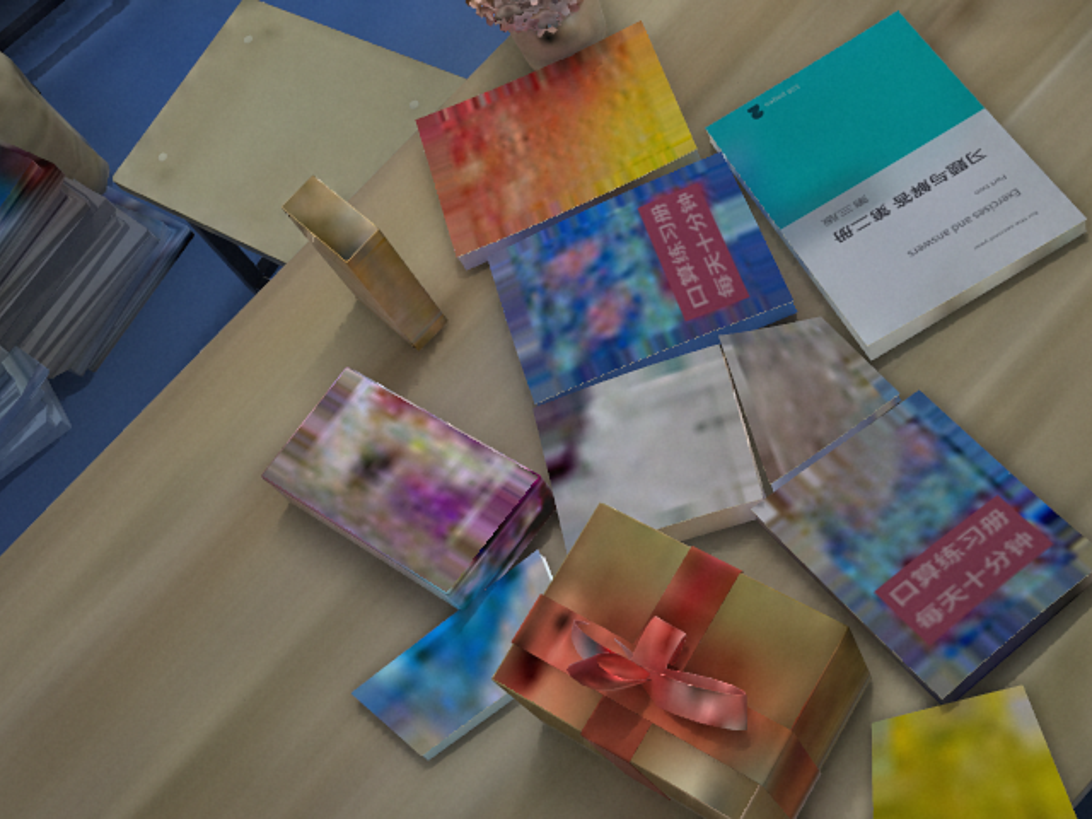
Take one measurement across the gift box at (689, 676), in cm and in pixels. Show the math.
True span ~ 22.3 cm
Endpoints: (538, 597), (830, 751)
Span in the image = sqrt((830 - 538)**2 + (751 - 597)**2) = 330 px
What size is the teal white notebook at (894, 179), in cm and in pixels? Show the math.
True span ~ 19.1 cm
Endpoints: (793, 255), (987, 112)
Span in the image = sqrt((987 - 793)**2 + (255 - 112)**2) = 241 px
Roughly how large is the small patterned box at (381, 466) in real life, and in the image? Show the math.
True span ~ 21.1 cm
Endpoints: (305, 418), (520, 555)
Span in the image = sqrt((520 - 305)**2 + (555 - 418)**2) = 255 px
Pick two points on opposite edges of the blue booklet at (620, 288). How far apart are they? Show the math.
True span ~ 21.6 cm
Endpoints: (510, 334), (760, 231)
Span in the image = sqrt((760 - 510)**2 + (334 - 231)**2) = 270 px
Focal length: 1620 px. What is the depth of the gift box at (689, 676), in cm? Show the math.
Depth = focal length * true span / span in the image = 1620 * 22.3 / 330 = 109.5 cm
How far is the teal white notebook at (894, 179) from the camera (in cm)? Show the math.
Depth = focal length * true span / span in the image = 1620 * 19.1 / 241 = 128.4 cm
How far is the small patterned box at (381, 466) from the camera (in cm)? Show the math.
Depth = focal length * true span / span in the image = 1620 * 21.1 / 255 = 134.0 cm
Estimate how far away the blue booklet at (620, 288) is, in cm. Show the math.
Depth = focal length * true span / span in the image = 1620 * 21.6 / 270 = 129.6 cm
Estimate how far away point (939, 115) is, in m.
1.287
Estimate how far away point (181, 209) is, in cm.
188.7
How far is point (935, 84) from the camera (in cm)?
129.9
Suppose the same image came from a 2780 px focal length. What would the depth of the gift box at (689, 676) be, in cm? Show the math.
Depth = focal length * true span / span in the image = 2780 * 22.3 / 330 = 187.9 cm
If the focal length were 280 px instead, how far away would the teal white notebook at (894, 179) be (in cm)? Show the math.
Depth = focal length * true span / span in the image = 280 * 19.1 / 241 = 22.2 cm
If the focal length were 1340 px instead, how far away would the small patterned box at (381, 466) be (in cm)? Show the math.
Depth = focal length * true span / span in the image = 1340 * 21.1 / 255 = 110.9 cm
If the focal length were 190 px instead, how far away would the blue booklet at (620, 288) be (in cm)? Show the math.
Depth = focal length * true span / span in the image = 190 * 21.6 / 270 = 15.2 cm
